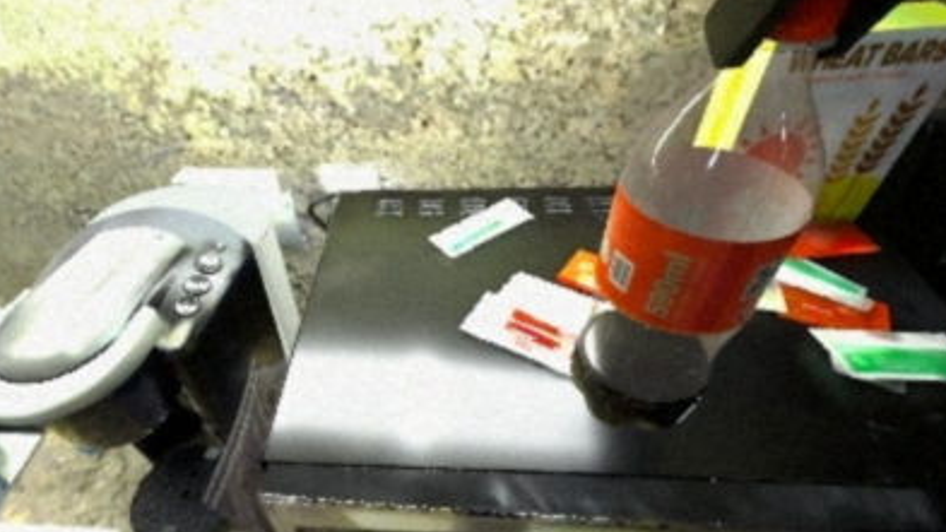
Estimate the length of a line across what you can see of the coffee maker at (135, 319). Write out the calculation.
True span ≈ 22.8 cm
Endpoints: (100, 450), (167, 207)
Apparent span = √((167 − 100)² + (450 − 207)²) = 252 px
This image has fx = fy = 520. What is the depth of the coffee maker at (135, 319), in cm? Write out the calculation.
Distance from the camera = focal length × true span / apparent span = 520 × 22.8 / 252 = 47.0 cm
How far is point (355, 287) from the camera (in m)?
0.433
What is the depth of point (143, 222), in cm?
49.2
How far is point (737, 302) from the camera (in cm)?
21.2
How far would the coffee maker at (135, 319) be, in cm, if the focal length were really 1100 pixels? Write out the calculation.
Distance from the camera = focal length × true span / apparent span = 1100 × 22.8 / 252 = 99.5 cm
